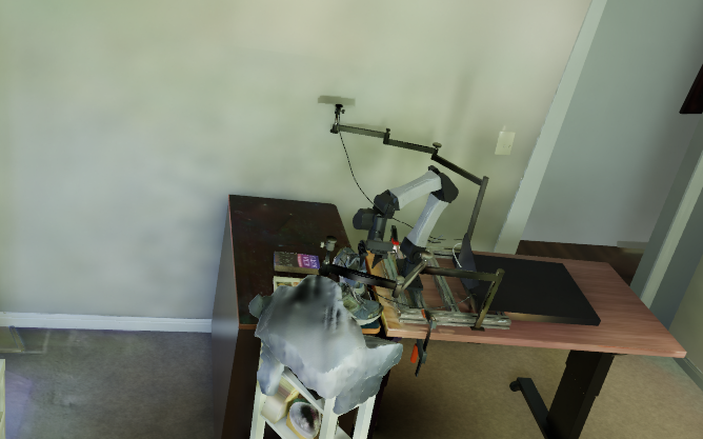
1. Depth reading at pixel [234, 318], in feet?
8.0
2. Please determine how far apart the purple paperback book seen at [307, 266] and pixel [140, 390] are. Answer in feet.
3.3
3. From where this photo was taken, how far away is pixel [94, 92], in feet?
9.0
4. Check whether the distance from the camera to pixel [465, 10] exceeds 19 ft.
nope
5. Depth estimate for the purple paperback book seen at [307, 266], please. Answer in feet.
8.5
